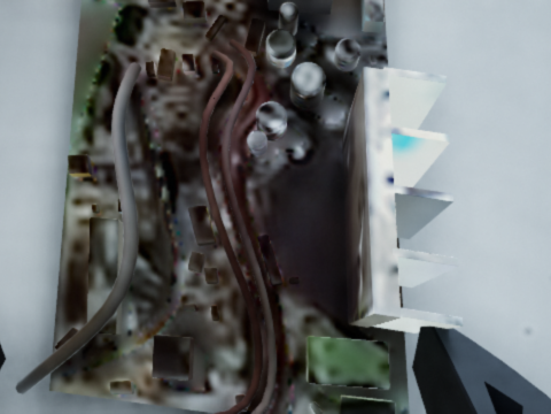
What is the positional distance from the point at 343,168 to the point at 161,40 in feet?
0.175

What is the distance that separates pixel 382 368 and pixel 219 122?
0.066 meters

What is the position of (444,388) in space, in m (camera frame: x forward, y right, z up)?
(0.110, 0.029, -0.031)

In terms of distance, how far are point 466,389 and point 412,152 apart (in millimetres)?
43

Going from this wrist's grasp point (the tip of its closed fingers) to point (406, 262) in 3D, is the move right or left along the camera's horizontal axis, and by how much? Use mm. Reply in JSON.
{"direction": "right", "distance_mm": 36}

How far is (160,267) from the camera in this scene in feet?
0.470

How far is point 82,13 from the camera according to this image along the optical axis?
0.156 metres

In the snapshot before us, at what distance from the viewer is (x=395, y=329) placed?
14.1 centimetres

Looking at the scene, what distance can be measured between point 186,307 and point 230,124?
1.61 inches

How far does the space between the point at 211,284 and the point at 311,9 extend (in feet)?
0.231

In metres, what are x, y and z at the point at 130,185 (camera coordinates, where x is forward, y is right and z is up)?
(0.131, -0.029, 0.004)

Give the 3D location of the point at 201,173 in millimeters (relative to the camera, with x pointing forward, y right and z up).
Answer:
(149, -17, 8)

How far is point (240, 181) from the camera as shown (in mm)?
149

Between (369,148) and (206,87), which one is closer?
(369,148)

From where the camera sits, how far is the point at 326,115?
0.154m

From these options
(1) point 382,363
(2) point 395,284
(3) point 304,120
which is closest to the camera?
(2) point 395,284

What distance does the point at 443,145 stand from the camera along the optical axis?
0.115m

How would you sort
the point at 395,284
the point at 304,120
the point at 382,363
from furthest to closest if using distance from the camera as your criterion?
the point at 304,120 > the point at 382,363 > the point at 395,284

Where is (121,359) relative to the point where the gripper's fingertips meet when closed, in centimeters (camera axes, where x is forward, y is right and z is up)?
(1.5, -2.0, -0.7)

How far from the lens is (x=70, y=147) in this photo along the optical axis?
14.8cm

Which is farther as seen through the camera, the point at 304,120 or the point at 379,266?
the point at 304,120

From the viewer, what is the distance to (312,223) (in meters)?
0.148

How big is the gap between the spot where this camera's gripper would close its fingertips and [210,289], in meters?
0.021

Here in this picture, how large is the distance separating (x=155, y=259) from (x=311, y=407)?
46mm

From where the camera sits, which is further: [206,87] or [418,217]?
[206,87]

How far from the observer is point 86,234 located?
144 mm
